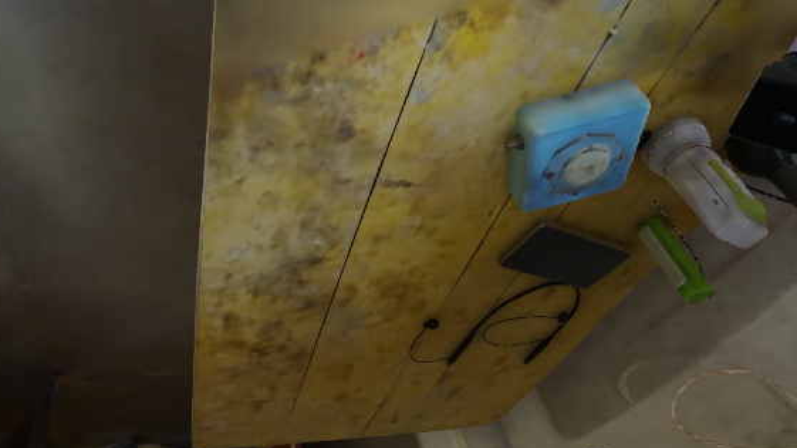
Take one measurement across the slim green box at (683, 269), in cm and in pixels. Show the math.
Physical size ≈ 10.7 cm
Opposite edges: (648, 219), (705, 299)
Size in pixels = √((705 - 648)² + (299 - 219)²) = 98 px
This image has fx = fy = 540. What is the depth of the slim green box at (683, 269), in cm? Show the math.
Distance = focal length × physical size / size in pixels = 540 × 10.7 / 98 = 59.0 cm
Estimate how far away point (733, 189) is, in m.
0.46
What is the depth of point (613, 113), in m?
0.45
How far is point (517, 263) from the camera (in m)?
0.64
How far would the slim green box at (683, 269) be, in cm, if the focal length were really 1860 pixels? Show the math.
Distance = focal length × physical size / size in pixels = 1860 × 10.7 / 98 = 203.1 cm
